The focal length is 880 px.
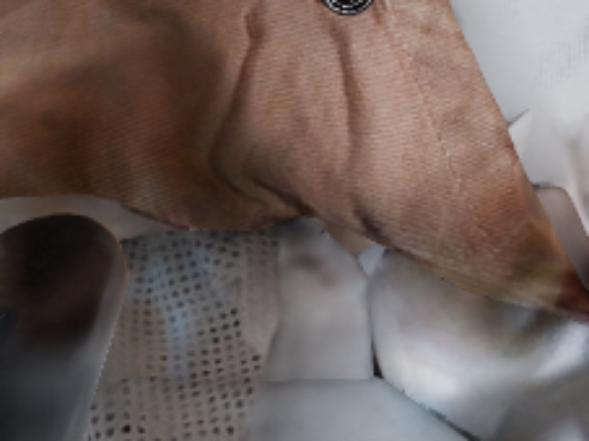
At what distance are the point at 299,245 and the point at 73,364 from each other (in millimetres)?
103

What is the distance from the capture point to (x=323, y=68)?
0.160 m

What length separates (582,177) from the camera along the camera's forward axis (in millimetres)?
195

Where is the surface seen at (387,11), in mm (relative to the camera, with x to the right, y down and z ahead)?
(16, -36, 152)

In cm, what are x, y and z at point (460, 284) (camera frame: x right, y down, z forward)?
(3.3, 1.3, 17.5)

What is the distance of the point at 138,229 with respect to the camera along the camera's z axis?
198 millimetres

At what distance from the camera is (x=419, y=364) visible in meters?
0.191

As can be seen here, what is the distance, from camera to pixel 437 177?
0.531 ft

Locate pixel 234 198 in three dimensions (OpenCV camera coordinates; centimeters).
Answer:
(-1.2, -0.4, 17.7)

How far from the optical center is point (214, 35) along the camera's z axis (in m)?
0.164

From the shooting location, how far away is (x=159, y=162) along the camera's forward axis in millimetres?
174

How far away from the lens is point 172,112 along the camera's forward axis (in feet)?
0.563

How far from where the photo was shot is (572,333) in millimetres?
186
